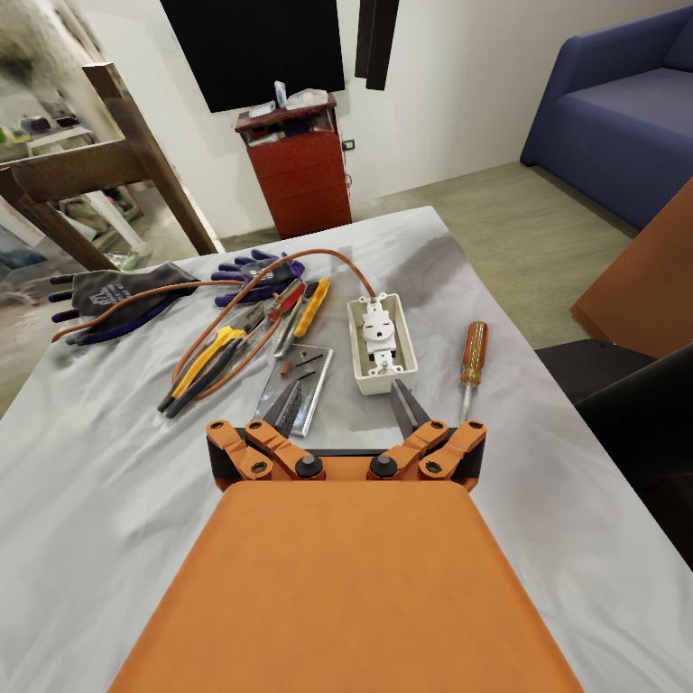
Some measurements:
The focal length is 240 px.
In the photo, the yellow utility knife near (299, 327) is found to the left of the gripper.
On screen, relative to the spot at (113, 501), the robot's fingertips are higher.
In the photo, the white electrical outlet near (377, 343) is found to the right of the gripper.
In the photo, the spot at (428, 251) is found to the right of the gripper.
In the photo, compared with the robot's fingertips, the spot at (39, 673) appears lower.
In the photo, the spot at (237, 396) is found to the left of the gripper.
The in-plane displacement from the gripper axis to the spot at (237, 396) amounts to 13.6 centimeters to the left and 5.2 centimeters down.
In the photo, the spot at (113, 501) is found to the left of the gripper.
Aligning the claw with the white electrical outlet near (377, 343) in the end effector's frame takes 3.2 centimeters to the right and 2.6 centimeters up.
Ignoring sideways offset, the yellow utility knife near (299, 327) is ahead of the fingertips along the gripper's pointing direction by 13.1 centimeters.
